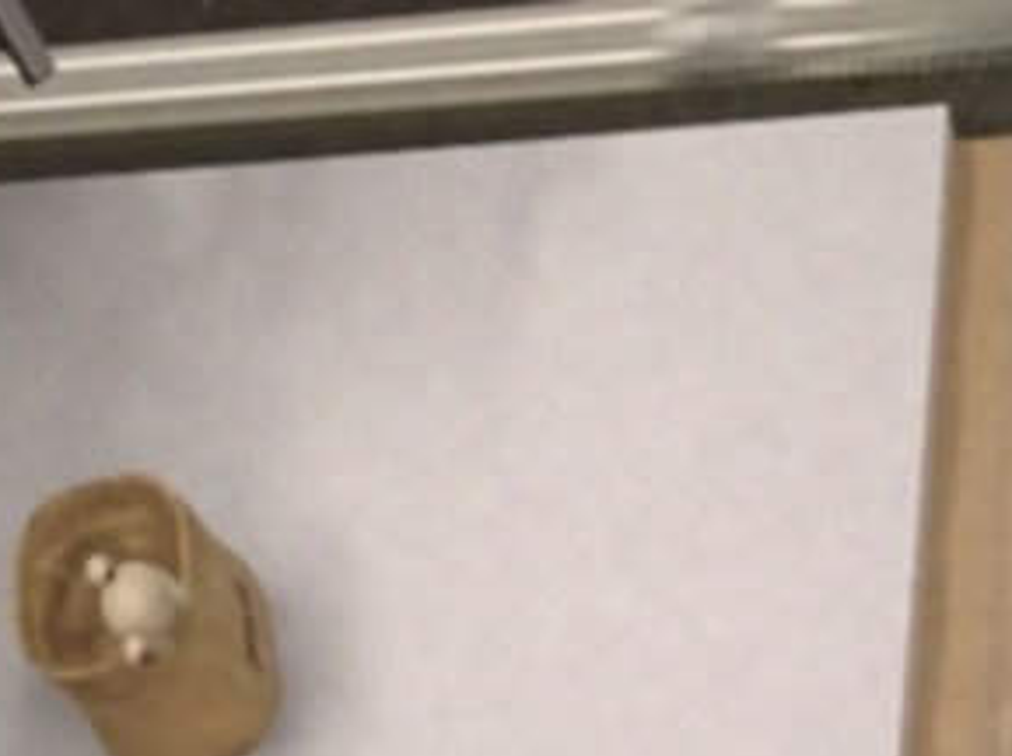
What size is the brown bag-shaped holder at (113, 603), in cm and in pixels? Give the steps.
True span ≈ 10.9 cm
Edge pixels: (45, 503), (254, 752)
Span in pixels = √((254 - 45)² + (752 - 503)²) = 325 px
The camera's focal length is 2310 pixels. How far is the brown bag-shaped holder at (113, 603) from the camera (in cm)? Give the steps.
Distance = focal length · true span / span in pixels = 2310 · 10.9 / 325 = 77.5 cm
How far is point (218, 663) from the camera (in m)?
0.767
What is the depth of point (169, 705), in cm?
76.6
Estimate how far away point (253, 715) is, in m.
0.785
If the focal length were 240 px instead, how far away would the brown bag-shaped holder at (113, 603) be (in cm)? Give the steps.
Distance = focal length · true span / span in pixels = 240 · 10.9 / 325 = 8.0 cm
